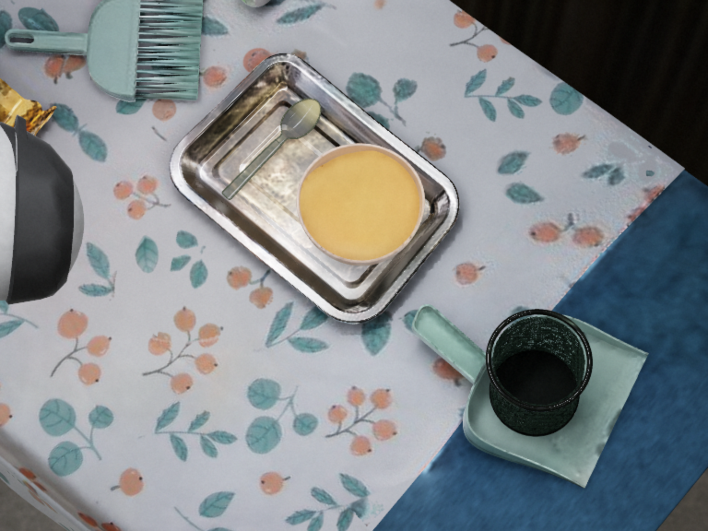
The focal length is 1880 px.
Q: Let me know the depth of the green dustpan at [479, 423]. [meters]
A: Its depth is about 1.73 m.
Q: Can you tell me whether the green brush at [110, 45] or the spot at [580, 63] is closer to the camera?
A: The green brush at [110, 45], it seems.
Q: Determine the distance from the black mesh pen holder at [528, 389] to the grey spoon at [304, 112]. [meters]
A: 0.35 m
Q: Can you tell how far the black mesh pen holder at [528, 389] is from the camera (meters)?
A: I'd say 1.74 m.
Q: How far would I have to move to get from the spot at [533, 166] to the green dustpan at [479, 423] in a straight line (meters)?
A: My estimate is 0.26 m.
